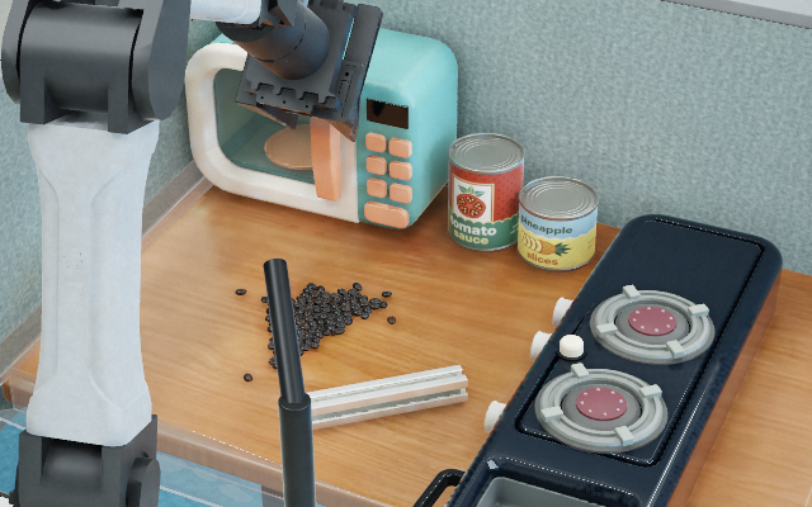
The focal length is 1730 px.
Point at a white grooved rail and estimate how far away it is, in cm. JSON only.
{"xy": [368, 401], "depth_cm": 131.1}
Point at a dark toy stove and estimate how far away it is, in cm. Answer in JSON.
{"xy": [626, 352], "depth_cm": 128.6}
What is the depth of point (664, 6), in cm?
141.8
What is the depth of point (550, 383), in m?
1.26
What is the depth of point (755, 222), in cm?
148.3
